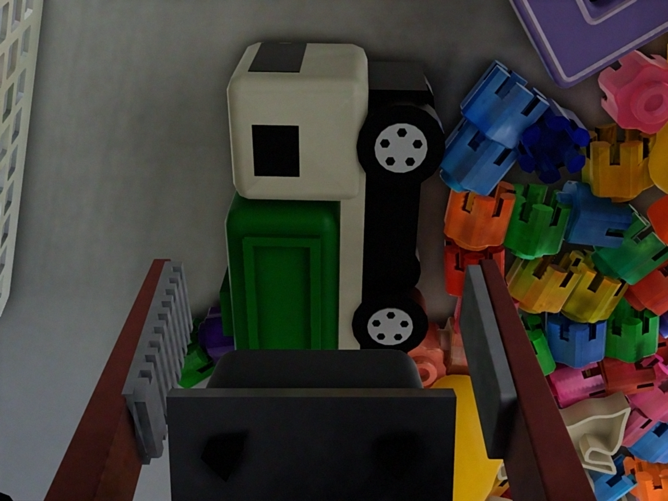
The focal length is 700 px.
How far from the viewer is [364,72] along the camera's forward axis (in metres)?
0.167

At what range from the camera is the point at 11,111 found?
7.03 inches

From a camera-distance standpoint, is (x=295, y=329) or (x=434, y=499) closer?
(x=434, y=499)

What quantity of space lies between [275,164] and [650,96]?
97 millimetres

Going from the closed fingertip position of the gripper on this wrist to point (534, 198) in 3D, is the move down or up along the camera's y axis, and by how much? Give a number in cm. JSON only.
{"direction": "up", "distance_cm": 2.6}

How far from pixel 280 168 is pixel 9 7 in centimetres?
6.9

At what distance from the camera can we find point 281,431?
0.066 m

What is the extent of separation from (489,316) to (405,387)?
7.7 centimetres

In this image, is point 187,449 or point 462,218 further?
point 462,218

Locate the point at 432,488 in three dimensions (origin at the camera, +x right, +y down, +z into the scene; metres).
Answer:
(0.009, 0.023, 0.067)

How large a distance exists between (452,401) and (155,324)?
0.292ft

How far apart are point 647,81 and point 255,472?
0.155 metres

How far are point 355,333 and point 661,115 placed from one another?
9.8 centimetres

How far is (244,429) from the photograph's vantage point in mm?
66

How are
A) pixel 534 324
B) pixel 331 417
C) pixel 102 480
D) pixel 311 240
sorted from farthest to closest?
pixel 534 324 → pixel 311 240 → pixel 102 480 → pixel 331 417

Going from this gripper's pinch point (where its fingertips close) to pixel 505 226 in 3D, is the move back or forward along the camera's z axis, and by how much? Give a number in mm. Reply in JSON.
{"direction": "forward", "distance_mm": 35}

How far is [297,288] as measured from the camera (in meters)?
0.185

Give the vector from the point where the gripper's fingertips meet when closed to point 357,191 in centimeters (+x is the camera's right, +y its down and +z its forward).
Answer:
(0.8, -2.5, 0.8)

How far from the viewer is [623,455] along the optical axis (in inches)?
10.29

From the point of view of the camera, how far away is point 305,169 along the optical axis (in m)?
0.169

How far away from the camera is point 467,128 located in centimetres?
18.7

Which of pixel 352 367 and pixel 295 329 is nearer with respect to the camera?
pixel 352 367

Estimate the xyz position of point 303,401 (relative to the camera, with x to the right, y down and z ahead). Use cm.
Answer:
(-0.3, 1.4, 6.5)

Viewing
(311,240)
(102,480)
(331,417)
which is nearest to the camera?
(331,417)

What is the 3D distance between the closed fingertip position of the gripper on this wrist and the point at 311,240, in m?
0.017

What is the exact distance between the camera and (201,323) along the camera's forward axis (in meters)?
0.229

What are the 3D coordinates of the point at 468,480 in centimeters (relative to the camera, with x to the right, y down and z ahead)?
(4.2, 7.1, 21.6)
